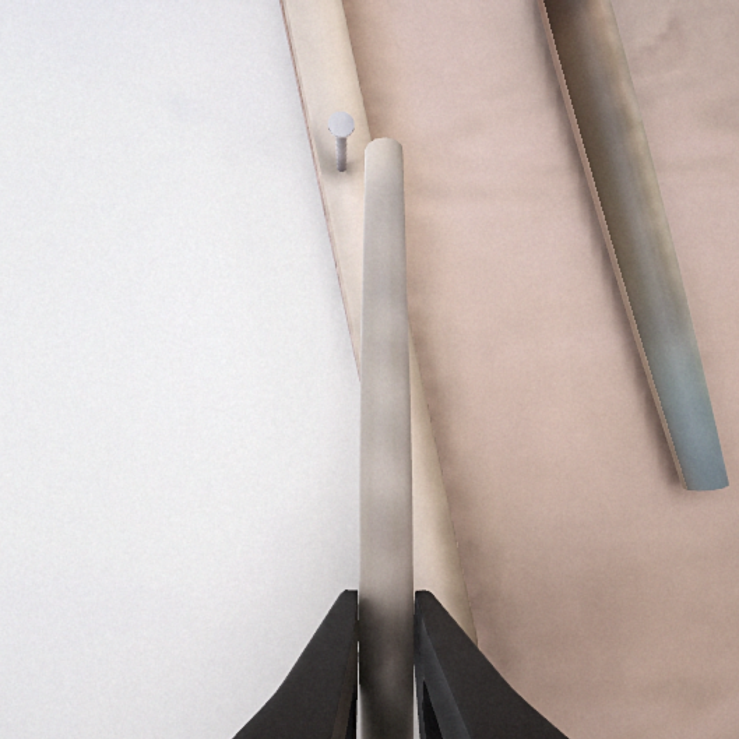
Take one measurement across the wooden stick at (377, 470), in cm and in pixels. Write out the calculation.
Actual size ≈ 1.0 cm
Opposite edges: (359, 470), (411, 470)
Size in the image = 411 - 359 = 52 px
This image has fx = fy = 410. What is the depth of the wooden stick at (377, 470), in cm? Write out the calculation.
Depth = focal length · actual size / size in the image = 410 · 1.0 / 52 = 7.9 cm
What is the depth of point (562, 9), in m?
0.14
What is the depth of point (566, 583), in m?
0.15
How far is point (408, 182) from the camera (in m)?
0.15
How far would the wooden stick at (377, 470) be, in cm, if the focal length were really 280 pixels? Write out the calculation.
Depth = focal length · actual size / size in the image = 280 · 1.0 / 52 = 5.4 cm
